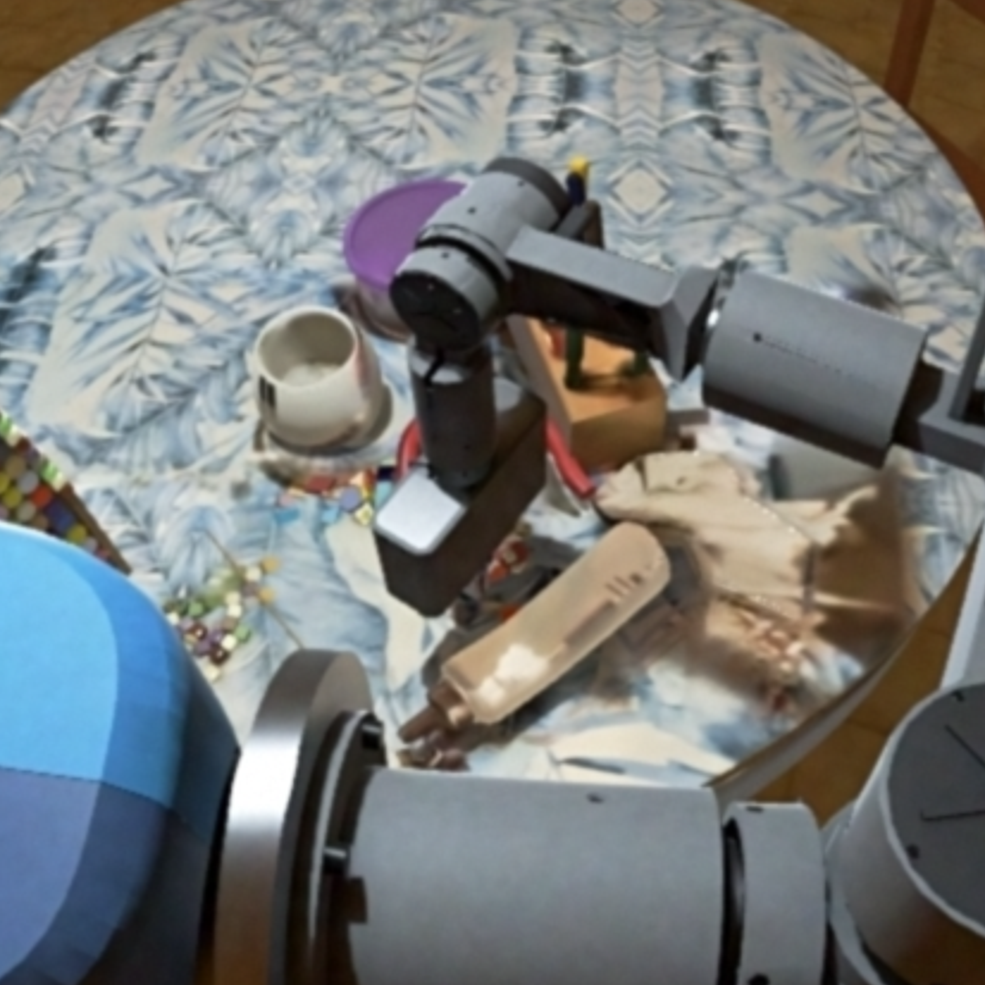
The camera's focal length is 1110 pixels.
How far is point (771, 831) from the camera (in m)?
0.325
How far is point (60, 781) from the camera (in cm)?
27.2
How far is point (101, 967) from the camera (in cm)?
25.8
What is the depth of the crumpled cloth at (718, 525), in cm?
88.7
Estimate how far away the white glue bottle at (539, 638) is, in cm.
79.8
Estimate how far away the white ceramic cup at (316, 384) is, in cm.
91.2
